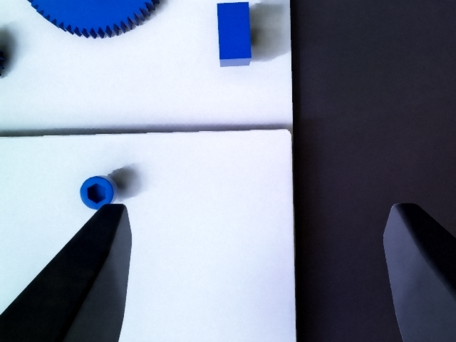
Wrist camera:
Q: How far is the surface at 450,229 laterally from where the fingertips are?
A: right 9.3 centimetres
Q: From the tips of the fingers, how far forward along the approach axis is the blue rectangular plug at pixel 240,53?
A: roughly 10.1 centimetres
Q: Lateral offset direction of the surface at 13,201 relative to the TCP: left or right?
A: left
Q: Which way, and how far, should the hand shift sideways to be centered on the surface at 158,189?
A: left 3.4 centimetres
Q: aligned with the blue rectangular plug at pixel 240,53 within 3 centimetres? Reply YES or NO.
A: YES
Q: How far must I push the gripper forward so the fingertips line up with the surface at 13,201?
A: roughly 7.6 centimetres
